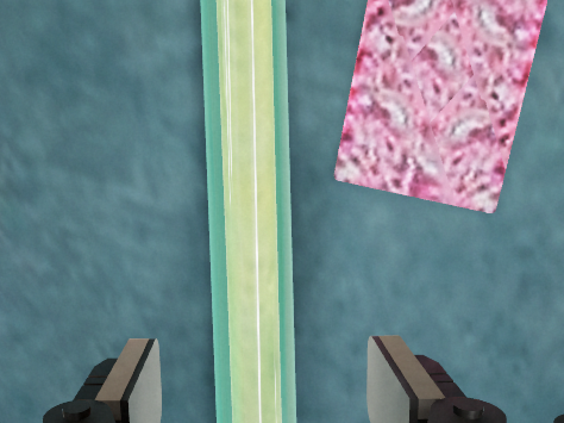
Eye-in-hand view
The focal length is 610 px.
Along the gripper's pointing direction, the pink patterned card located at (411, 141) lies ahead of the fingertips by 3 in.
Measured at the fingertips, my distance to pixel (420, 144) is 4 in.
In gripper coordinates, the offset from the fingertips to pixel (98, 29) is 2 in left, 4 in up and 3 in forward.
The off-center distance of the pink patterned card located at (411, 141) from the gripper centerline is 2 in right.
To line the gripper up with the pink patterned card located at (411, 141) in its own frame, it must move 2 in up.
